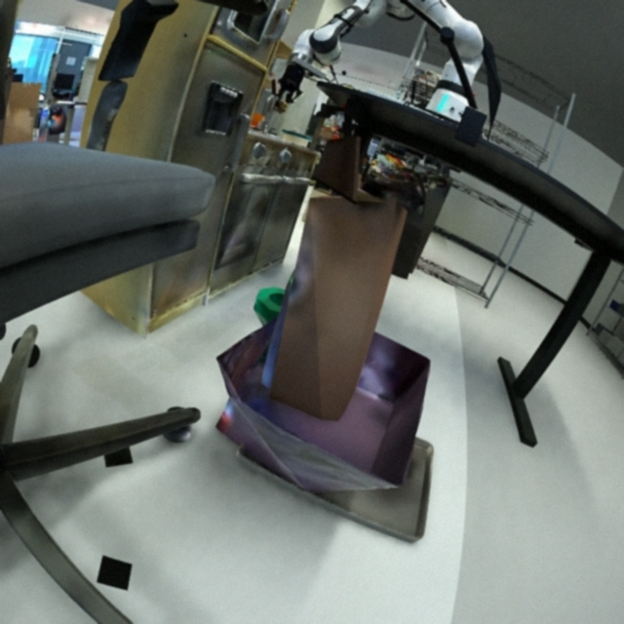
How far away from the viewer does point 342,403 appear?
21.93 inches

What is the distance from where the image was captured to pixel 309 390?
1.779 feet

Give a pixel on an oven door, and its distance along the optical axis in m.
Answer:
[238, 233], 1.005 m

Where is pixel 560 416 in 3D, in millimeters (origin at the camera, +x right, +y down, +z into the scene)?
(1171, 495, 1110)

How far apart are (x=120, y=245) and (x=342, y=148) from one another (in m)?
0.233

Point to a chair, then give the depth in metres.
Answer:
[112,224], 0.208 metres

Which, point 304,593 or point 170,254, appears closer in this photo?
point 170,254

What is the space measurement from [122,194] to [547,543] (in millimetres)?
1097

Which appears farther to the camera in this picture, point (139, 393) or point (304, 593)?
point (139, 393)

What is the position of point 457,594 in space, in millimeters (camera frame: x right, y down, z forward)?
(286, 554, 395)

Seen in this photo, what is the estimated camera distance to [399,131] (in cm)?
91.7

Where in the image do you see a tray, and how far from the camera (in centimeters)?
[369, 507], 55.2 centimeters

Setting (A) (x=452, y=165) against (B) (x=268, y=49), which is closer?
(B) (x=268, y=49)

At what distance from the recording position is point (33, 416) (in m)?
0.437

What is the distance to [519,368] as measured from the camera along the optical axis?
142.1 centimetres

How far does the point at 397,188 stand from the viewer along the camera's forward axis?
179.8 centimetres

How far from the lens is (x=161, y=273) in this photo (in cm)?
72.4

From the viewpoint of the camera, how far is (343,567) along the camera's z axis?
0.426 m

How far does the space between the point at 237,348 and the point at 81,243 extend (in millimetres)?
300

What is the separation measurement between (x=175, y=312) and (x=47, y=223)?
0.763m
